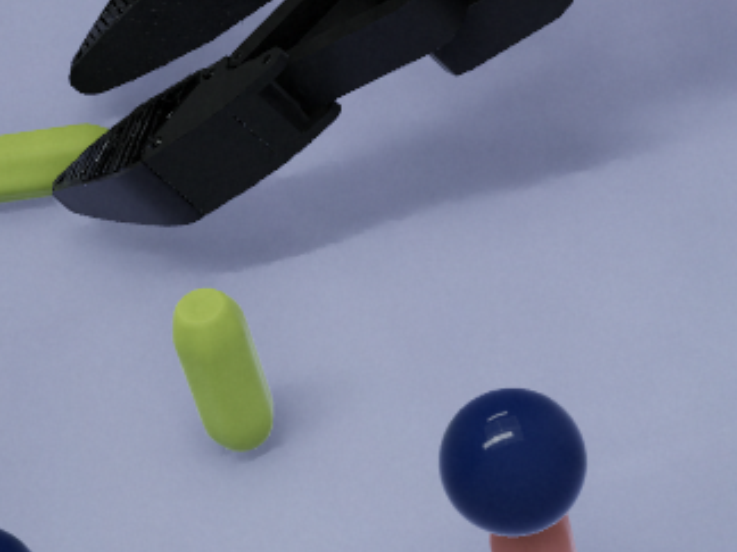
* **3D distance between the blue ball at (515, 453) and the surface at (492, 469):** 0.6 centimetres.
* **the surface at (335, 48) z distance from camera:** 73.7 centimetres.
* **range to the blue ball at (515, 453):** 61.3 centimetres.
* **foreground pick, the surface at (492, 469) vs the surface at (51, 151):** The surface at (492, 469).
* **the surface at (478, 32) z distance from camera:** 74.0 centimetres.
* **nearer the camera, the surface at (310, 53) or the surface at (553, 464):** The surface at (553, 464).
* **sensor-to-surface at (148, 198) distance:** 76.9 centimetres.
